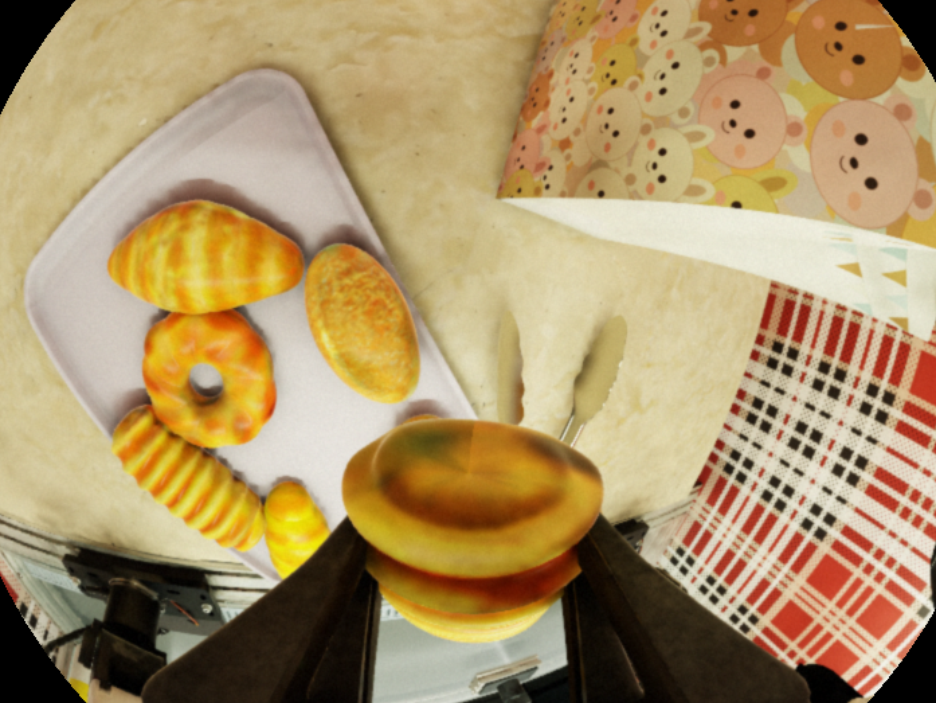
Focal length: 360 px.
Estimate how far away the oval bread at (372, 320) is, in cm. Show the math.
Real span ≈ 6.2 cm
Edges: (317, 348), (406, 303)
Apparent span = √((406 - 317)² + (348 - 303)²) = 100 px
Distance = focal length · real span / apparent span = 360 · 6.2 / 100 = 22.3 cm
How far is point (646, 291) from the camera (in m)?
0.345
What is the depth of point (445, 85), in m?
0.211
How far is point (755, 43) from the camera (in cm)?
6.9
